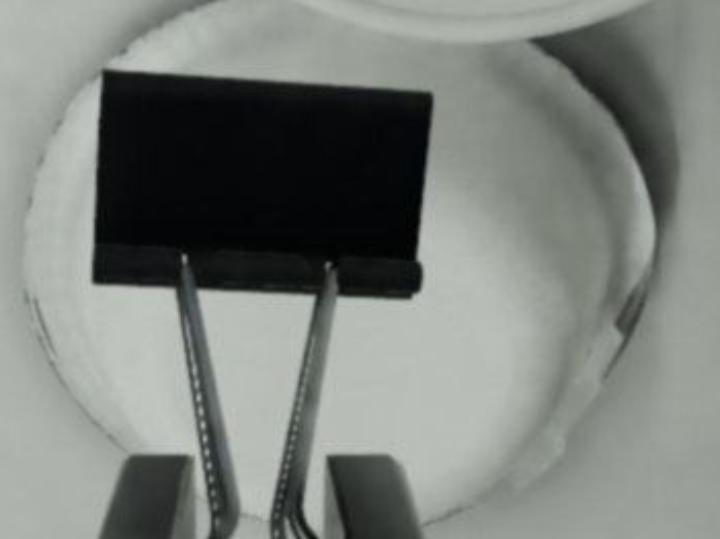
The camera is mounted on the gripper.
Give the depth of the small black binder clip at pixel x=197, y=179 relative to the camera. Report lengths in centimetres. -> 14.2
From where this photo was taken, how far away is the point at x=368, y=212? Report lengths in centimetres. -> 14.6
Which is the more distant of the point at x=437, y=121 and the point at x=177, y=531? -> point at x=437, y=121
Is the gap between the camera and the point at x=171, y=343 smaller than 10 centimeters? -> No.
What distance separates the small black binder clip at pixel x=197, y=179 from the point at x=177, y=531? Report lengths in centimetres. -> 4.1
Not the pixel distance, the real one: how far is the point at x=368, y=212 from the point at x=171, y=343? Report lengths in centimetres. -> 18.2
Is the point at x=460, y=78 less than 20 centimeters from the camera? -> No.
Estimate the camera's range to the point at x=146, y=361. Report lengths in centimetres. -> 32.5
